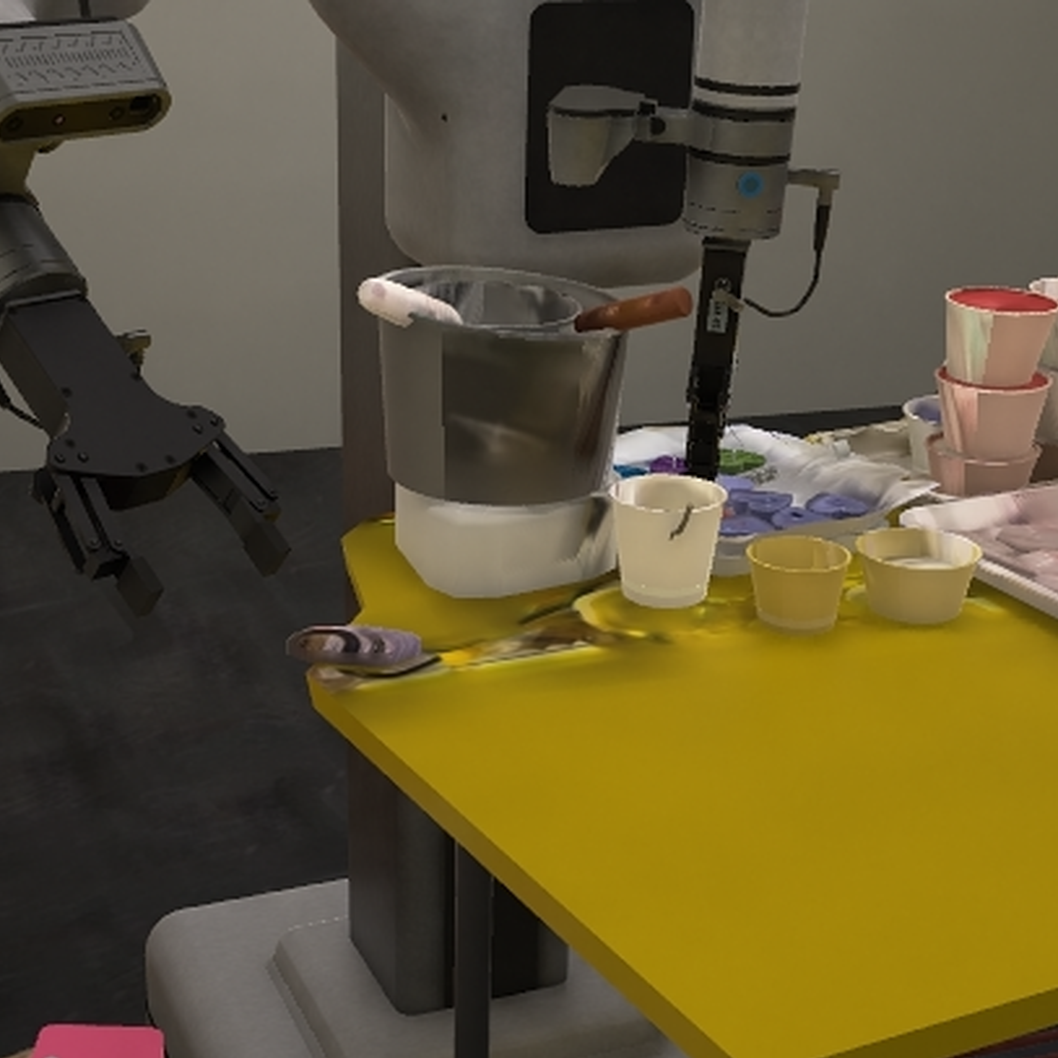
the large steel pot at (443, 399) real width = 133mm
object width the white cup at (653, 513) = 55mm
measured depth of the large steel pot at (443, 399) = 1067mm
